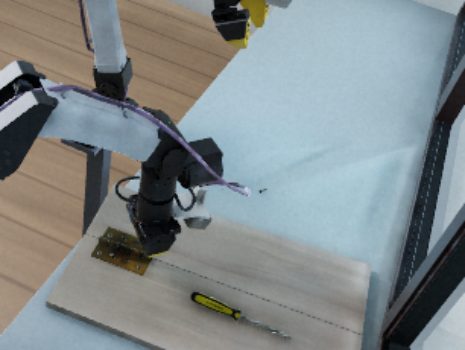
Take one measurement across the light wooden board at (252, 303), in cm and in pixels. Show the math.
True span ≈ 52.0 cm
Opposite edges: (83, 235), (361, 347)
Span in pixels = √((361 - 83)² + (347 - 235)²) = 300 px
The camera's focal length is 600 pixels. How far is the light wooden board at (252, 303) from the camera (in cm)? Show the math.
Distance from the camera = focal length × true span / span in pixels = 600 × 52.0 / 300 = 104.0 cm
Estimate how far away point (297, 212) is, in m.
1.25
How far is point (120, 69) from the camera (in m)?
1.22
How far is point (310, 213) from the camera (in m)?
1.25
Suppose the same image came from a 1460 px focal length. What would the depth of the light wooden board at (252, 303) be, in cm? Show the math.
Distance from the camera = focal length × true span / span in pixels = 1460 × 52.0 / 300 = 253.1 cm
